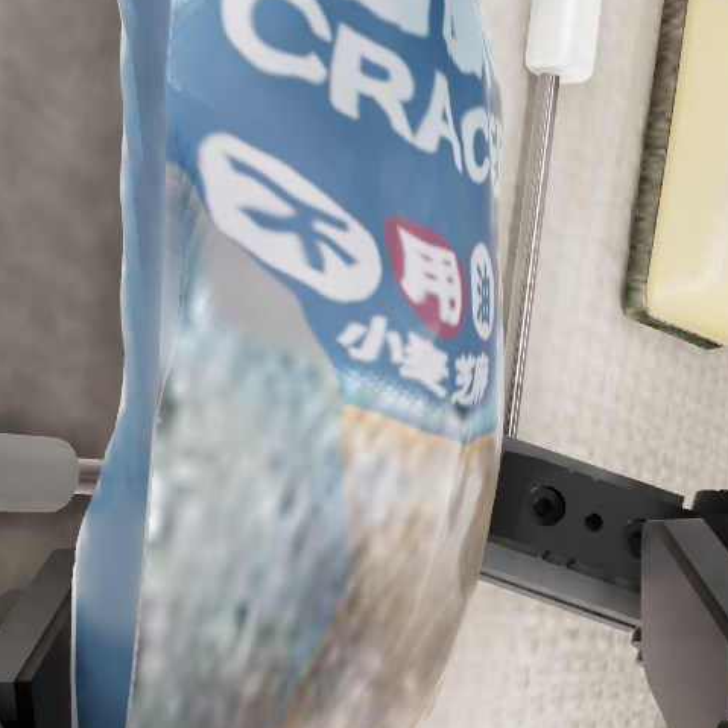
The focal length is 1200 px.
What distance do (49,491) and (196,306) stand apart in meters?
0.050

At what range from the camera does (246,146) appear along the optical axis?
0.108 meters

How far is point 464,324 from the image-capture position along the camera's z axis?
12.5 cm

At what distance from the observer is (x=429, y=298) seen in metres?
0.120

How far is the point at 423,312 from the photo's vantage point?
0.391 ft

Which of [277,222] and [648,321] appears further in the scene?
[648,321]

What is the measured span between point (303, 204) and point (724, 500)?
109 mm

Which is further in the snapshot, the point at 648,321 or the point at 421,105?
the point at 648,321

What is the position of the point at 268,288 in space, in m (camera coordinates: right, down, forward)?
(-0.009, -0.007, 0.108)

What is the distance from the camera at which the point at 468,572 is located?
0.146 meters

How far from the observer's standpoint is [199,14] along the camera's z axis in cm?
10.4

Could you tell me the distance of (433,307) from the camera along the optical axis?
120mm

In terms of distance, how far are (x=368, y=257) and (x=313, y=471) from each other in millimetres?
21

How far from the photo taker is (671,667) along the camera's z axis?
0.139 m

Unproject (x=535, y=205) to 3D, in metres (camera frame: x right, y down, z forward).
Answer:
(0.034, -0.032, 0.239)

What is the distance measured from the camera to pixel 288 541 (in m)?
0.114

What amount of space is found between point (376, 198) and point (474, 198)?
0.69 inches

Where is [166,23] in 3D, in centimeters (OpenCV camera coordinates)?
(-1.8, -3.2, 11.2)

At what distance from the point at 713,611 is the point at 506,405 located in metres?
0.119

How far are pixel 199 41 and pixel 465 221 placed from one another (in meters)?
0.036
